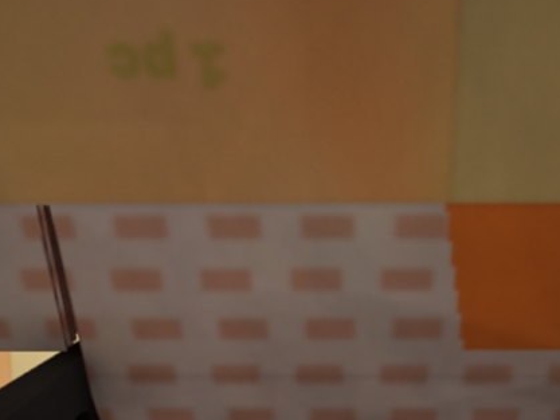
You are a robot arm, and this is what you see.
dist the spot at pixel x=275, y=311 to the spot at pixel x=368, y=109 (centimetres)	3.6
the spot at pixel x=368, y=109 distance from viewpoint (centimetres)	7.9
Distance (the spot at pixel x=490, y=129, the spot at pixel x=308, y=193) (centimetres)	2.7
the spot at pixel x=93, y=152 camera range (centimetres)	8.6
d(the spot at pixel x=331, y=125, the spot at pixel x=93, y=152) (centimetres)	3.4
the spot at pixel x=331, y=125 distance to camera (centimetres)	8.0
